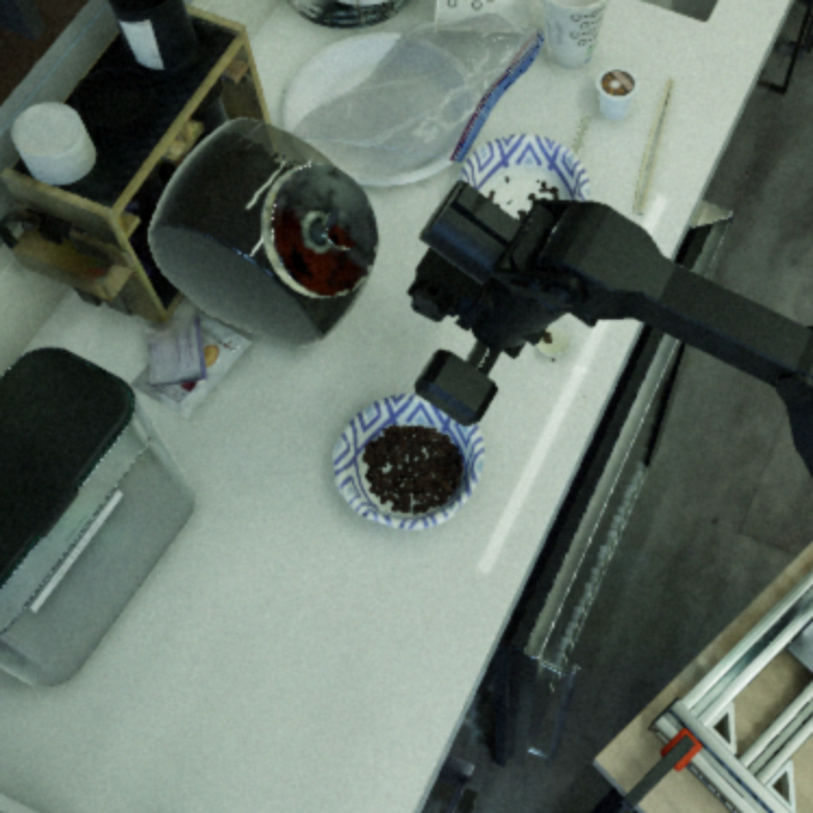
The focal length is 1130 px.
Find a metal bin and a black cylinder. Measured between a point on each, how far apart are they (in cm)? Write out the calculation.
Metal bin: at (16, 572), depth ~ 89.2 cm
Black cylinder: at (144, 16), depth ~ 106.3 cm
Gap across the image ~ 50.6 cm
Depth gap = 106.3 - 89.2 = 17.1 cm
Straight-line distance = sqrt(gap across the image**2 + depth gap**2) = sqrt(50.6**2 + 17.1**2) = 53.4 cm
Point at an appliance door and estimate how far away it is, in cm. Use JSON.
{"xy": [548, 603], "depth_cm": 116.9}
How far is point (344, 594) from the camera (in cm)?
111.2
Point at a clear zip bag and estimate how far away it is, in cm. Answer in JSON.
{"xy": [431, 114], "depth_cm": 127.4}
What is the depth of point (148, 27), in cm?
107.5
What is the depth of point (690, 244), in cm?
136.8
